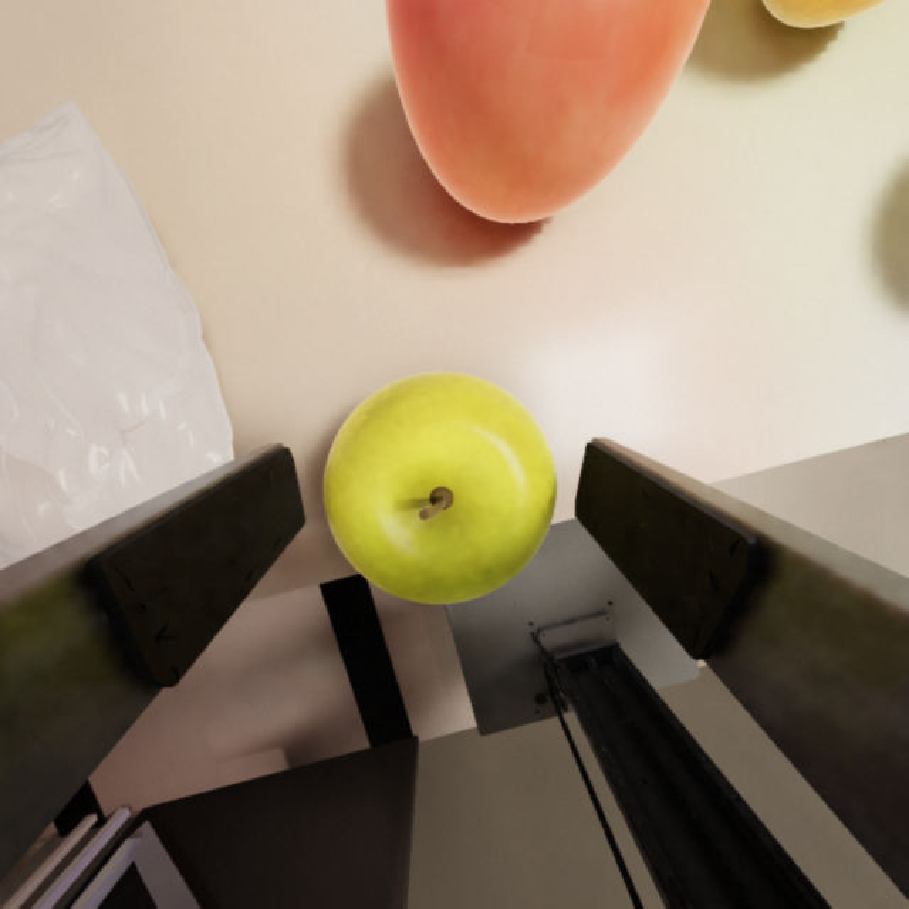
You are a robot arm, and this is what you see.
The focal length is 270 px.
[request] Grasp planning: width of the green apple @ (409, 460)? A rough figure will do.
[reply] From the image, the width of the green apple @ (409, 460) is estimated at 0.06m.
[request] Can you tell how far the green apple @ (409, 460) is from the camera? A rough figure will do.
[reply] The range from the camera to the green apple @ (409, 460) is 0.06m.
